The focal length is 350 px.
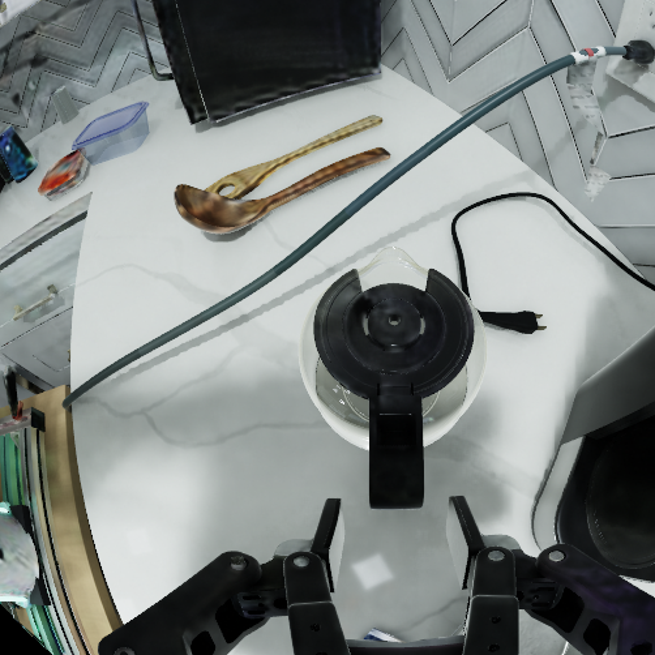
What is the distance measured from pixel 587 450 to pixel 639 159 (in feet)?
0.954

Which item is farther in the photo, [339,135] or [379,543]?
[339,135]

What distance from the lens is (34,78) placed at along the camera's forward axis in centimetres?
62.2

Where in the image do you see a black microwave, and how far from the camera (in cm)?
[272,33], 40.6 cm

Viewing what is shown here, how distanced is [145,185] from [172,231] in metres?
0.147

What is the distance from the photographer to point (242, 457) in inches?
10.54

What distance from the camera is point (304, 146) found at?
442mm

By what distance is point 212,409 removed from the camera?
29.0cm

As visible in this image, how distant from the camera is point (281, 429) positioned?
275 millimetres

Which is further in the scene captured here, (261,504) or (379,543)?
(261,504)

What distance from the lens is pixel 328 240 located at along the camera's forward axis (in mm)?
361

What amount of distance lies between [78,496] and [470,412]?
62.1 centimetres

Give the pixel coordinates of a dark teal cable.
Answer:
(583, 76)

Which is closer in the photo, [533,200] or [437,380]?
[437,380]

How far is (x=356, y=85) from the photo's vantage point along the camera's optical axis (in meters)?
0.546

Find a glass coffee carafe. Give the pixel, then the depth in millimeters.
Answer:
[359,363], 191 millimeters

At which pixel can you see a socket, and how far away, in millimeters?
(650, 8), 104 millimeters

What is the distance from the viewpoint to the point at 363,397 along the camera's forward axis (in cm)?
18.0

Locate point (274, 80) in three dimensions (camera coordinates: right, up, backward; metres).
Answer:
(-0.105, 0.408, -0.481)

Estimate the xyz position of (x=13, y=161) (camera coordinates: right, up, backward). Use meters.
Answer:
(-0.807, 0.347, -0.555)

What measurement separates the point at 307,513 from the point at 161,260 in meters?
0.314

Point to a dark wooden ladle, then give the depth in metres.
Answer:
[228,218], 0.386 metres
